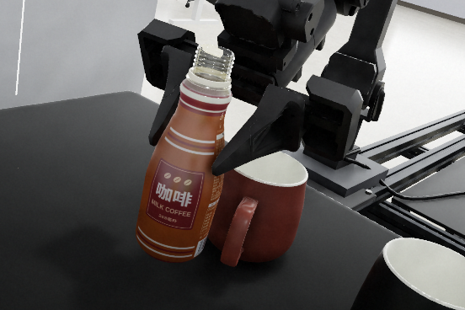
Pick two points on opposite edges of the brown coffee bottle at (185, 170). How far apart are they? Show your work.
Actual size: about 16.5 cm
Edges: (163, 261), (217, 45)
Apparent size = sqrt((217 - 163)^2 + (261 - 45)^2) = 223 px
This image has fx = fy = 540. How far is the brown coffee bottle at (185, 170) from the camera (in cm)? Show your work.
Depth = focal length * actual size / apparent size = 540 * 16.5 / 223 = 40.0 cm
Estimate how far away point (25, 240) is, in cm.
46.6
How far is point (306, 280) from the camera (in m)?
0.499
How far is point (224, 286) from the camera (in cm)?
46.6
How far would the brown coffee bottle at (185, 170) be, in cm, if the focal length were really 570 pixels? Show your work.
Depth = focal length * actual size / apparent size = 570 * 16.5 / 223 = 42.2 cm
